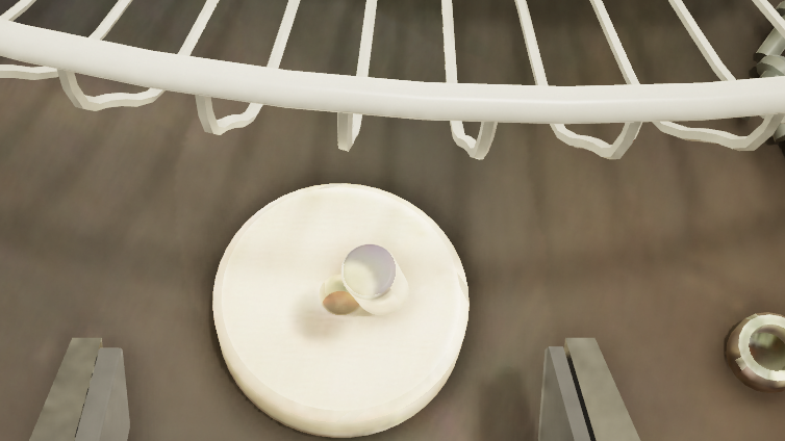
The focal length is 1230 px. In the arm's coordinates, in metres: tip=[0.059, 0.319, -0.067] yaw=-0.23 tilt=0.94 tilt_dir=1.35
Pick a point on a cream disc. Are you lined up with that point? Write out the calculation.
Cream disc: at (372, 293)
Spot straight below the gripper: (332, 418)
Error right in the image ~ 0.006 m
Error up in the image ~ 0.015 m
Image right, in the arm's axes = (cos(yaw), sin(yaw)) = (cos(-0.23), sin(-0.23)) = (0.974, -0.228)
Image up, in the arm's axes = (-sin(yaw), cos(yaw)) = (0.228, 0.974)
Move = error right * image right + error up * image up = 0.006 * (0.974, -0.228) + 0.015 * (0.228, 0.974) = (0.009, 0.013) m
Goal = tip + move = (0.059, 0.319) + (0.009, 0.013) = (0.068, 0.332) m
Length of the move = sqrt(0.009**2 + 0.013**2) = 0.016 m
Lined up (within 0.02 m)? 0.016 < 0.02, so yes
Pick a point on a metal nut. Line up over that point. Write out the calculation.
Metal nut: at (758, 348)
Spot straight below the gripper: (332, 418)
Error right in the image ~ 0.070 m
Error up in the image ~ 0.015 m
Image right, in the arm's axes = (cos(yaw), sin(yaw)) = (cos(-0.23), sin(-0.23)) = (0.974, -0.228)
Image up, in the arm's axes = (-sin(yaw), cos(yaw)) = (0.228, 0.974)
Move = error right * image right + error up * image up = 0.070 * (0.974, -0.228) + 0.015 * (0.228, 0.974) = (0.072, -0.001) m
Goal = tip + move = (0.059, 0.319) + (0.072, -0.001) = (0.131, 0.318) m
Length of the move = sqrt(0.072**2 + (-0.001)**2) = 0.072 m
Lined up already (within 0.02 m)? 0.072 >= 0.02, so no
